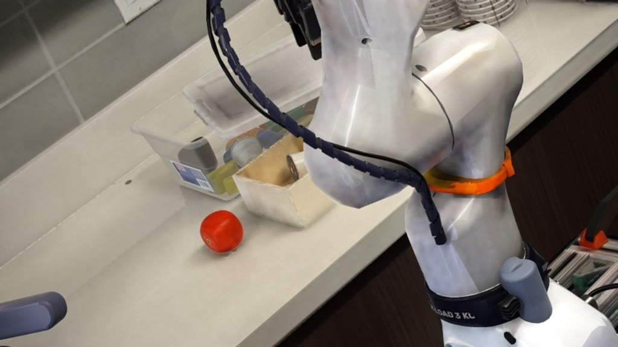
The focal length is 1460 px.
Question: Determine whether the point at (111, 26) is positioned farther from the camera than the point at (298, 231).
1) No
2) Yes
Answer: 2

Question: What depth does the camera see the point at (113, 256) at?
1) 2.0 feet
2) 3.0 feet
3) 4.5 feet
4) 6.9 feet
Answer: 4

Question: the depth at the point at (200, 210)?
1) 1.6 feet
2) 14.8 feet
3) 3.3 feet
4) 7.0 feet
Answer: 4

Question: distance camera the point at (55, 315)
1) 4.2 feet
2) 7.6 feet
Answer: 1

